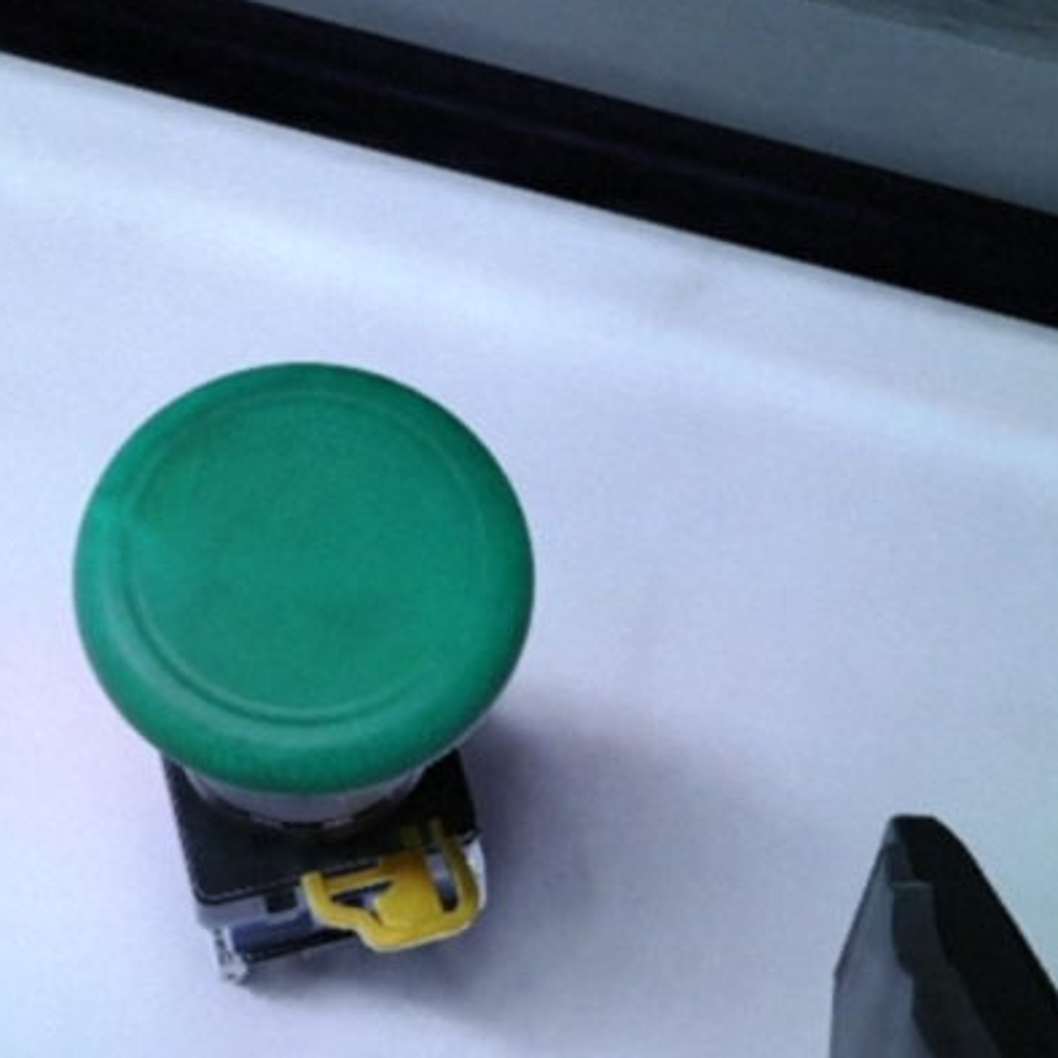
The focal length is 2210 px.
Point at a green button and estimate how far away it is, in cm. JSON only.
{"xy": [251, 533], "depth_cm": 17.9}
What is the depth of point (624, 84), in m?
0.275
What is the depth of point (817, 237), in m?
0.315
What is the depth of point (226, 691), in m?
0.174
